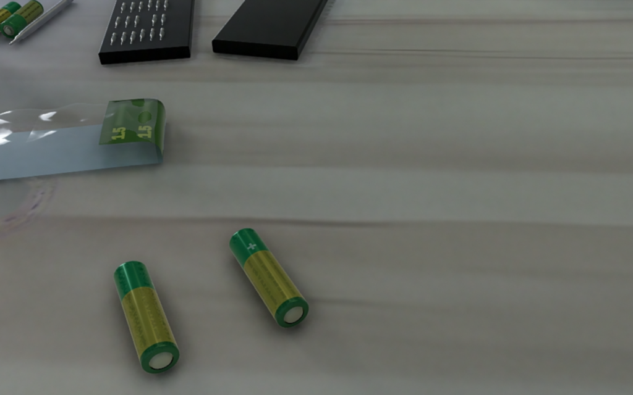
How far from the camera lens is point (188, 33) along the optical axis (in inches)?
16.94

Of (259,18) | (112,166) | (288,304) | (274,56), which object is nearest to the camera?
(288,304)

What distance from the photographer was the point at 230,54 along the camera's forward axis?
41.9 centimetres

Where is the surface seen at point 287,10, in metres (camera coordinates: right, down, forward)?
(-0.023, -0.147, 0.458)

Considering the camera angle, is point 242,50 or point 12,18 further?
point 12,18

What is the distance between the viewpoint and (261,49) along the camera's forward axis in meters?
0.410

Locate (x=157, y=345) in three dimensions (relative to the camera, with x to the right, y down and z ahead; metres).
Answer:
(-0.055, 0.051, 0.201)

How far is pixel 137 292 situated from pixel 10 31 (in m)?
0.324

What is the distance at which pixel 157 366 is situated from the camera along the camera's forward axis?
203 millimetres

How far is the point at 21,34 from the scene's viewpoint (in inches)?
17.50

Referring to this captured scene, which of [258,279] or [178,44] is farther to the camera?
[178,44]

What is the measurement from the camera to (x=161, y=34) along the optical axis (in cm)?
42.5

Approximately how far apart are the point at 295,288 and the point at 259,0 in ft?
1.065

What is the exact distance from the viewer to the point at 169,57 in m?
0.414

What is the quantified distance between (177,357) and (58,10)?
15.42 inches

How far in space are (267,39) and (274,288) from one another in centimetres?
24.3

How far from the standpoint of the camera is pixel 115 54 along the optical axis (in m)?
0.407
